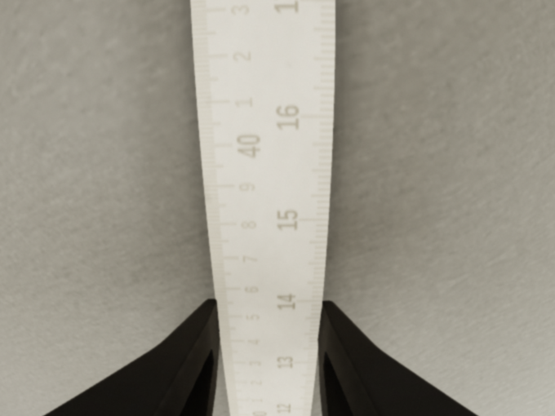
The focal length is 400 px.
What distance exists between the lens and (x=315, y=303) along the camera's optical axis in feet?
0.358

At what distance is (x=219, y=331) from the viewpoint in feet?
0.370

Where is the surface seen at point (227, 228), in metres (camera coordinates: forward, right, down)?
(0.098, -0.012, 0.005)

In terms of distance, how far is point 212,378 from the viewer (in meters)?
0.099

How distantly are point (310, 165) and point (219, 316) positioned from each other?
5.1 centimetres

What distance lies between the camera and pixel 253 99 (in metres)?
0.084

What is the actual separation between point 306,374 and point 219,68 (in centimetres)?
9.6

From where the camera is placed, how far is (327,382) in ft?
0.318

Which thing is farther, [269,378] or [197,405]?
[269,378]

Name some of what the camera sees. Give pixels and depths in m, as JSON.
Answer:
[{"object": "white ruler", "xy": [264, 81], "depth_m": 0.083}]

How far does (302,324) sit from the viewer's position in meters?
0.112

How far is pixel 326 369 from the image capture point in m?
0.099

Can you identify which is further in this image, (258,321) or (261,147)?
(258,321)

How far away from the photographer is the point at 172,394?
6.2 cm

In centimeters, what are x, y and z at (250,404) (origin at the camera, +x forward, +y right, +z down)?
(13.0, -0.9, 6.9)

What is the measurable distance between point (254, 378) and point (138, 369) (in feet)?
0.218

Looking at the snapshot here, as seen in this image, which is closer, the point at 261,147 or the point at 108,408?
the point at 108,408
